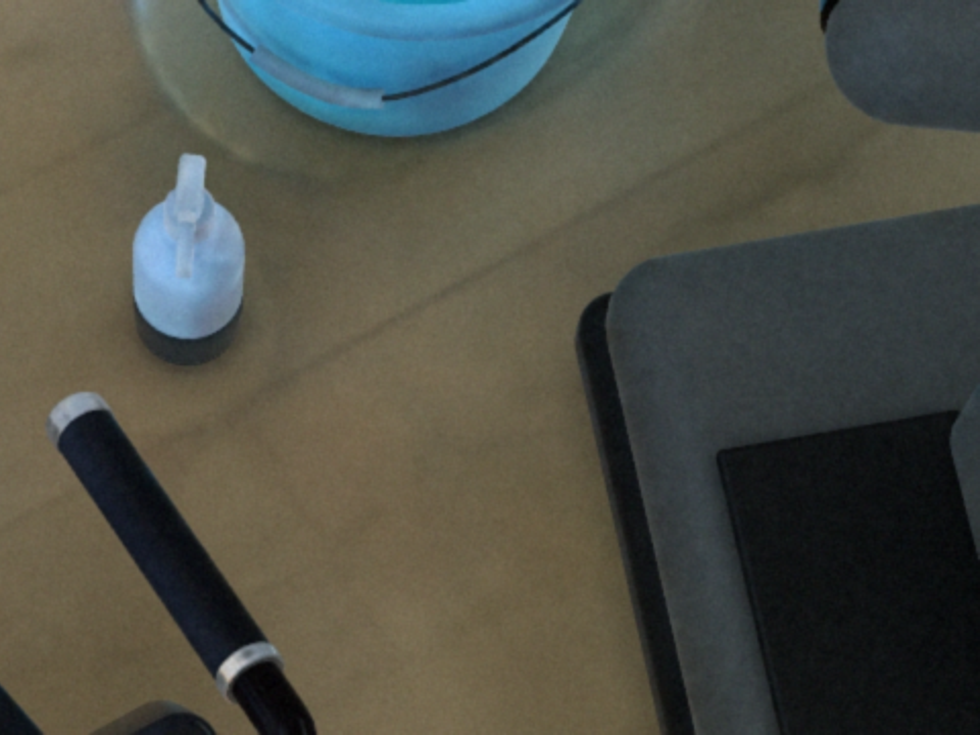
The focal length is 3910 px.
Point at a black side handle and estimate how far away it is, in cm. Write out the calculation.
Location: (190, 605)
Edge pixels: (155, 589), (208, 554)
Size in pixels = √((208 - 155)² + (589 - 554)²) = 64 px
Physical size ≈ 3.0 cm
Depth = focal length × physical size / size in pixels = 3910 × 3.0 / 64 = 183.3 cm
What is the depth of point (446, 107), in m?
2.514
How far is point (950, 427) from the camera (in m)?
2.302
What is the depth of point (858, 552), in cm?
227.4
